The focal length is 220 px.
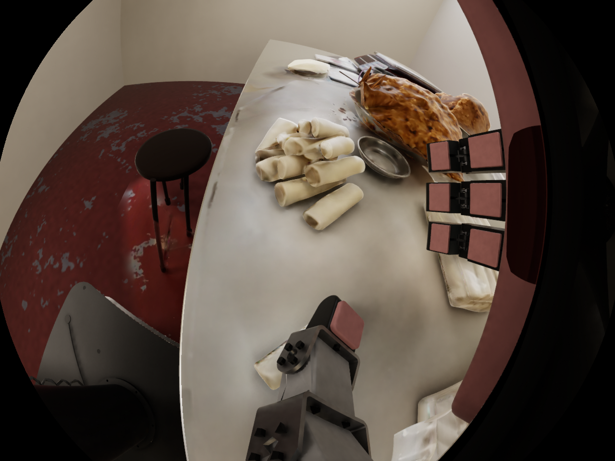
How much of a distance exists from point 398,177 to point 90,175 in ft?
6.134

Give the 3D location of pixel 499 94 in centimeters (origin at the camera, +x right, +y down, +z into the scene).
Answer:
(1.4, -1.0, 0.9)

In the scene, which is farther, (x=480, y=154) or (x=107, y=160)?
(x=107, y=160)

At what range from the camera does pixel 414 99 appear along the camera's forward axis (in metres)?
0.265

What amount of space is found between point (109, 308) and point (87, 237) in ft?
2.690

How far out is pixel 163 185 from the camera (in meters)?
0.882

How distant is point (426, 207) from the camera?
0.578 feet

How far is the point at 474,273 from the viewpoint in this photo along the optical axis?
0.169 metres

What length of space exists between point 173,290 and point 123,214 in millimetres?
593

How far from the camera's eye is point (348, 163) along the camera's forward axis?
204 mm

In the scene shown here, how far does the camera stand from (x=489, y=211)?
0.375 ft

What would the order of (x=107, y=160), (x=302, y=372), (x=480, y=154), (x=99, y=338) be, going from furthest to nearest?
(x=107, y=160) > (x=99, y=338) > (x=480, y=154) > (x=302, y=372)

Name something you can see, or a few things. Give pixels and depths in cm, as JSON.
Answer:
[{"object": "food container", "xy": [361, 111], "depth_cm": 33.9}, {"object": "roll", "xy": [322, 210], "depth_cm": 19.0}, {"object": "small steel bowl", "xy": [371, 147], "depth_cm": 30.6}]

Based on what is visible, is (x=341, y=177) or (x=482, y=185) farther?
(x=341, y=177)

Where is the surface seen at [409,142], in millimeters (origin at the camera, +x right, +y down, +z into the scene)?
(151, -129, 278)

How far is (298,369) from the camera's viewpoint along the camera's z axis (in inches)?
3.11

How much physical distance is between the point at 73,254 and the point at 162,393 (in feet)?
3.471

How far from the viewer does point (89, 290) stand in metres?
0.393
